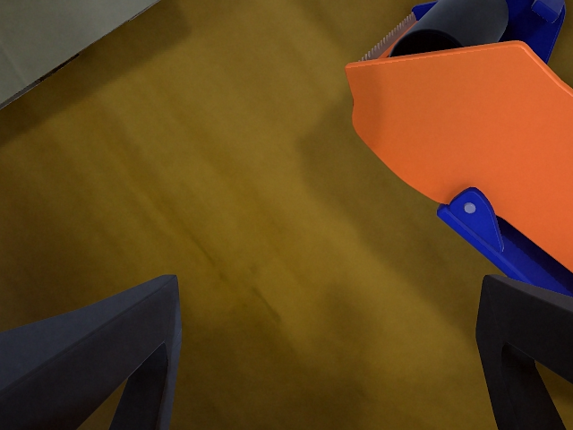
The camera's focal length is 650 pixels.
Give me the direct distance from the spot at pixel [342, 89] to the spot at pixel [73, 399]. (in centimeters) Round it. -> 17 centimeters
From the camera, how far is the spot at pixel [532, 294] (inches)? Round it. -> 4 inches
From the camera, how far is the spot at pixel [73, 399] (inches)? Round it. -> 3 inches
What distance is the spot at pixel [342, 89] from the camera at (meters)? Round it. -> 0.22 meters
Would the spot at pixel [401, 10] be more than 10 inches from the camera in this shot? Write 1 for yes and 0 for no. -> 0
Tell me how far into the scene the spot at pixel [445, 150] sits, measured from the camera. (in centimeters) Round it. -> 15 centimeters
